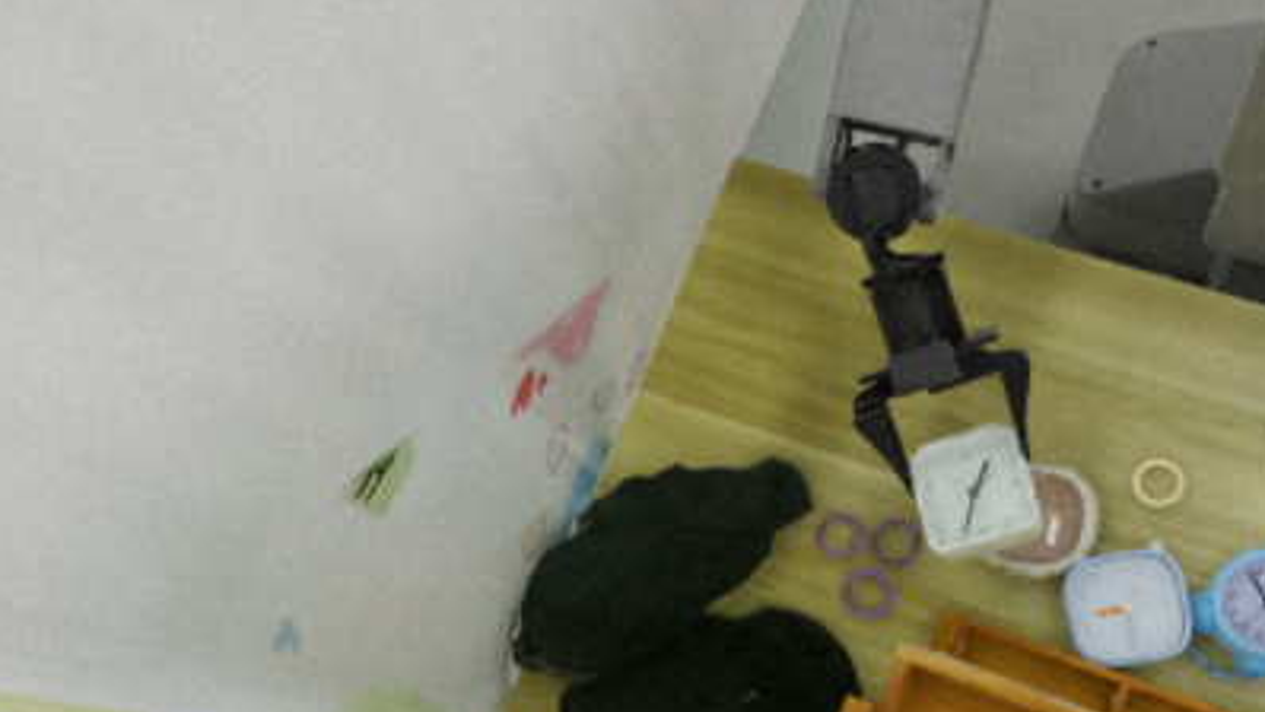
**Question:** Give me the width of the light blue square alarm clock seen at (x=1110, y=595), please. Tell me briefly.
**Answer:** The light blue square alarm clock seen at (x=1110, y=595): about 0.094 m.

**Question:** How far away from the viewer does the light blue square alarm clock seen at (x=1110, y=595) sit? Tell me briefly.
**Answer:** Around 1.039 m.

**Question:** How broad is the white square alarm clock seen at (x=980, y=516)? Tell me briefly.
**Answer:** 0.083 m wide.

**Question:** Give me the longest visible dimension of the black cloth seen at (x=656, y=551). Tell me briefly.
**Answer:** It's about 0.284 m long.

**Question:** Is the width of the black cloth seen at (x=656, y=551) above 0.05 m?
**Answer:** yes

